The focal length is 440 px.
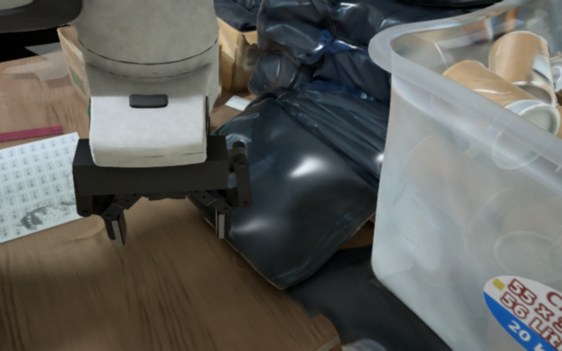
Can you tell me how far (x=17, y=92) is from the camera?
34.52 inches

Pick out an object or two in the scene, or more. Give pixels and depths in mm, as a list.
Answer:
- pink ruler (17, 134): 778 mm

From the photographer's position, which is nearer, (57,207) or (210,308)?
(210,308)

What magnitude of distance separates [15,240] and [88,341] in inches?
7.87

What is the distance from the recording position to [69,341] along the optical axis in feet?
1.70

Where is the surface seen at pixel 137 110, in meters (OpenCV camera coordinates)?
(-0.082, -0.037, 0.253)

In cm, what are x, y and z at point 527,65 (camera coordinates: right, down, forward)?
(25.9, -11.6, 46.5)

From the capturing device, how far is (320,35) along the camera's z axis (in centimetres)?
70.3

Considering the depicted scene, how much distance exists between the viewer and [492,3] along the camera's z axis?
2.009 ft

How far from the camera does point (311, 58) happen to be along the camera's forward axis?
0.71 meters

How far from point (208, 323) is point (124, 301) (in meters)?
0.11

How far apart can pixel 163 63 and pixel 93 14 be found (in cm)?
4.4

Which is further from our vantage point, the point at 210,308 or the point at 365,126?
the point at 365,126

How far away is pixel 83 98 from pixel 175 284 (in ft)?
1.57

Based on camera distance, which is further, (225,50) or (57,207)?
(225,50)

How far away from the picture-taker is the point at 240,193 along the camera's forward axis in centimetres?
38.8

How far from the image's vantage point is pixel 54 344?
51.3 centimetres

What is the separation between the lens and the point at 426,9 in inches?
24.57
